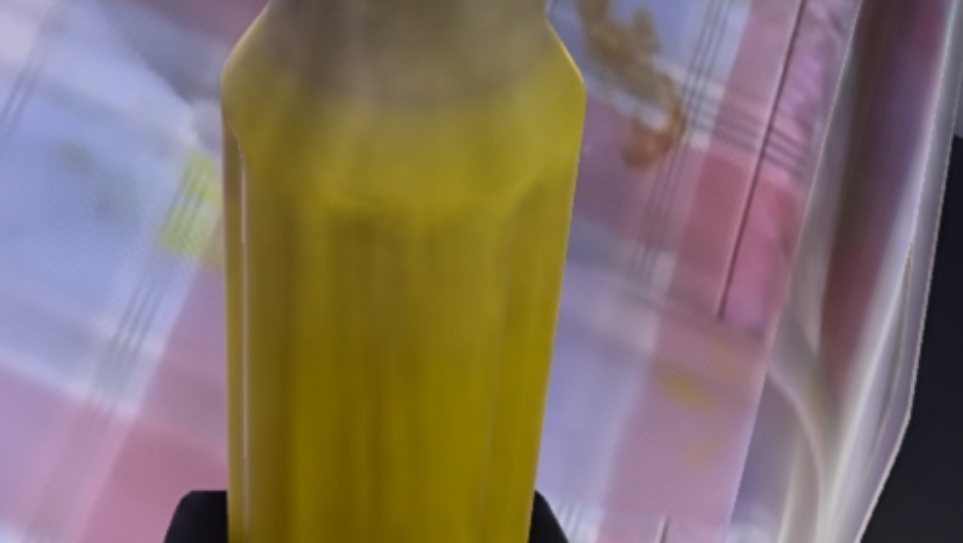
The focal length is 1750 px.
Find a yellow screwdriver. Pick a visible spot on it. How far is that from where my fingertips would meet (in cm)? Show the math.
Where the fingertips would meet: pixel (359, 533), depth ≈ 12.7 cm
Yellow screwdriver: pixel (394, 305), depth ≈ 9.1 cm
Ahead = object depth − fingertip depth = 9.1 − 12.7 = -3.6 cm
Right of the fingertips ≈ 0.0 cm
Down from the fingertips ≈ -1.9 cm
Distance = √(ahead² + right² + down²) = √((-3.6)² + 0.0² + (-1.9)²) = 4.1 cm
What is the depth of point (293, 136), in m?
0.088
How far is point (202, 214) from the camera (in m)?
0.363
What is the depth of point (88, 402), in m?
0.346
